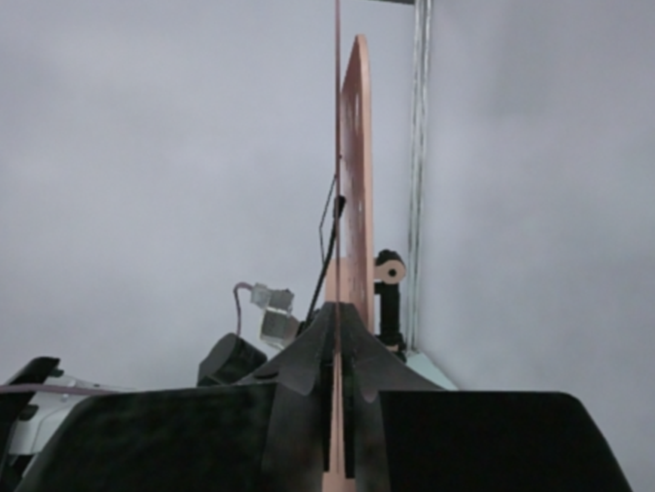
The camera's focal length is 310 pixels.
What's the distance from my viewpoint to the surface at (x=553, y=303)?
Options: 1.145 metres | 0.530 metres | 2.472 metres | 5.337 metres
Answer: 0.530 metres
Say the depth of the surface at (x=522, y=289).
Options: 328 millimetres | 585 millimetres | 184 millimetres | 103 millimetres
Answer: 585 millimetres
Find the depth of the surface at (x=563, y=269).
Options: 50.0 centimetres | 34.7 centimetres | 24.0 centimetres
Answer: 50.0 centimetres
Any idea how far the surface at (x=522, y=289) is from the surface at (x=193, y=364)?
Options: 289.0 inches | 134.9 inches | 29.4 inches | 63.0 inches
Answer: 29.4 inches
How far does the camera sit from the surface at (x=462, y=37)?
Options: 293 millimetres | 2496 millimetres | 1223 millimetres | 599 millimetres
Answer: 599 millimetres
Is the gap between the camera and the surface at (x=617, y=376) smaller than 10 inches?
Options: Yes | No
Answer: No
